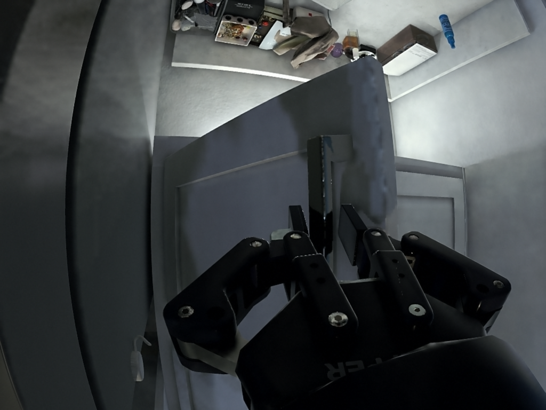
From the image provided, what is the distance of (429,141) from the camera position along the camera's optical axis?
0.866m

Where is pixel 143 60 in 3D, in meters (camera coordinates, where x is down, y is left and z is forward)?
(-0.182, 0.163, 0.299)

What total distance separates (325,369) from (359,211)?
0.121 meters

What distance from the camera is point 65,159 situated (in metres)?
0.107

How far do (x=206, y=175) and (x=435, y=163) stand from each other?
2.092 ft

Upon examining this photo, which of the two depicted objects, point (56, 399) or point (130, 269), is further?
point (130, 269)

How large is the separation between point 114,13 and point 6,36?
0.139m

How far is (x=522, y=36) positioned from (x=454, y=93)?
314 millimetres

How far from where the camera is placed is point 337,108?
0.610 feet

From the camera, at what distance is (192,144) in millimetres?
369

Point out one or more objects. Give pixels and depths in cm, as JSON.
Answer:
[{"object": "taupe bag", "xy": [325, 34], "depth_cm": 68.7}]

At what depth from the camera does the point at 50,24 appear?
67mm

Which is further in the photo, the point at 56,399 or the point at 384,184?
the point at 384,184

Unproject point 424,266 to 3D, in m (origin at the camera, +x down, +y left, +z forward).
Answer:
(0.030, -0.075, 0.124)

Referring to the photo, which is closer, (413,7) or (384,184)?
(384,184)

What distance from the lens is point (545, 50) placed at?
40.8 cm

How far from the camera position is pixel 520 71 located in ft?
1.636

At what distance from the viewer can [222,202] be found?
1.029 ft
